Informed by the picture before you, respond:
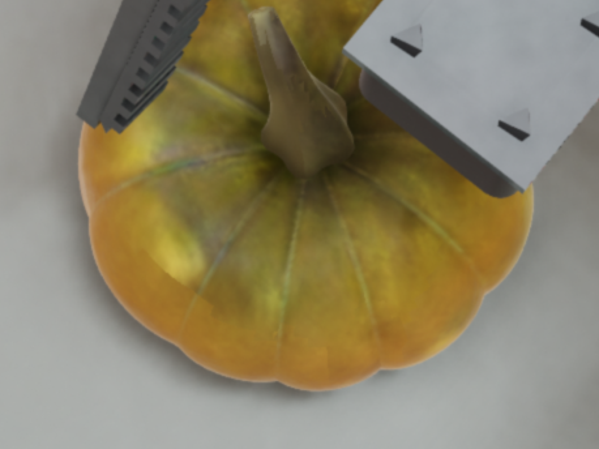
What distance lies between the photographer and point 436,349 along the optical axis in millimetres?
612

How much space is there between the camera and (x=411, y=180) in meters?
0.60

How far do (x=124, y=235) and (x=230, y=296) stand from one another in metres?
0.02

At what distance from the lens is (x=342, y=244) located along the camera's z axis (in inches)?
23.55

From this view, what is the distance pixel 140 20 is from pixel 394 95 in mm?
97

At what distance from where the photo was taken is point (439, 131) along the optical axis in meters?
0.43

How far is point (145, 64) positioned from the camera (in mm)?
522

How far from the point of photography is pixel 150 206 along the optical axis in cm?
60.1

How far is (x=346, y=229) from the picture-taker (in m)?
0.60

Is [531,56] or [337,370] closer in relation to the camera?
[531,56]

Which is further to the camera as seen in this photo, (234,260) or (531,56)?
(234,260)

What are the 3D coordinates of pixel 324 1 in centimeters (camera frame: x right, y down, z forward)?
(0.4, -3.8, 60.5)

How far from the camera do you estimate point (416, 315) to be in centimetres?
60.2

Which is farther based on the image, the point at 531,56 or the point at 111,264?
the point at 111,264

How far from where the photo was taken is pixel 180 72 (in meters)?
0.61

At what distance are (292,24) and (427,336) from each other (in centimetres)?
5.7

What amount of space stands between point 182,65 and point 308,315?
4.8 cm

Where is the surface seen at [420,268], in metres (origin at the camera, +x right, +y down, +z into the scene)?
(0.020, 0.007, 0.599)

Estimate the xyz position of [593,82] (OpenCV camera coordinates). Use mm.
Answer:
(34, -17, 420)

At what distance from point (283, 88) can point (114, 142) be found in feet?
0.12

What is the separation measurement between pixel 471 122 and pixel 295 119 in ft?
0.58
